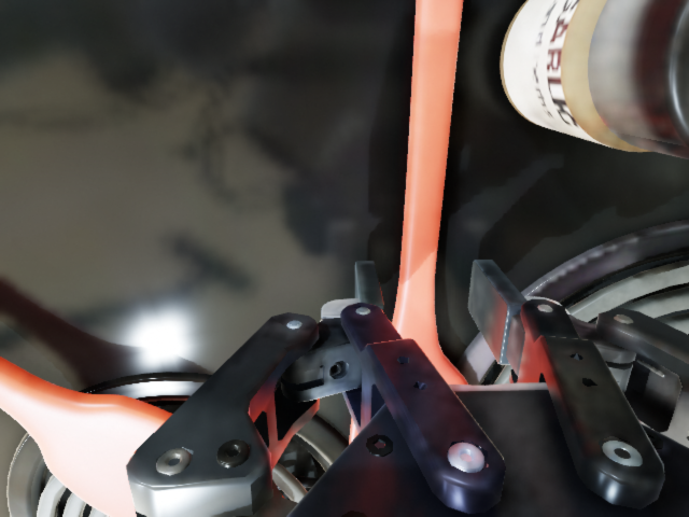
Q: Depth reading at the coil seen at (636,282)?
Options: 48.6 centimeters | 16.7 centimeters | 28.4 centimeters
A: 16.7 centimeters
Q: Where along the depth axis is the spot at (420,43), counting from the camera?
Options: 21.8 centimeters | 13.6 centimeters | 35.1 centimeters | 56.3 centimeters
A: 13.6 centimeters
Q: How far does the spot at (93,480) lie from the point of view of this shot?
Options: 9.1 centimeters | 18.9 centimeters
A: 18.9 centimeters
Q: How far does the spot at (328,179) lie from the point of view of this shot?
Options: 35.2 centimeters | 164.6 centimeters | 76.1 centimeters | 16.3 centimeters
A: 16.3 centimeters
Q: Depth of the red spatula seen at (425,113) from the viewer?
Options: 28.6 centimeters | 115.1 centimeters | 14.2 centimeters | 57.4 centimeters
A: 14.2 centimeters
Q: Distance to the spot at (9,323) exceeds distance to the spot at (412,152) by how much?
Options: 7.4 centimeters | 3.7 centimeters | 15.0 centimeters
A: 3.7 centimeters
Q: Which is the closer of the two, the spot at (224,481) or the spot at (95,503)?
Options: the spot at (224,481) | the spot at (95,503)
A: the spot at (224,481)
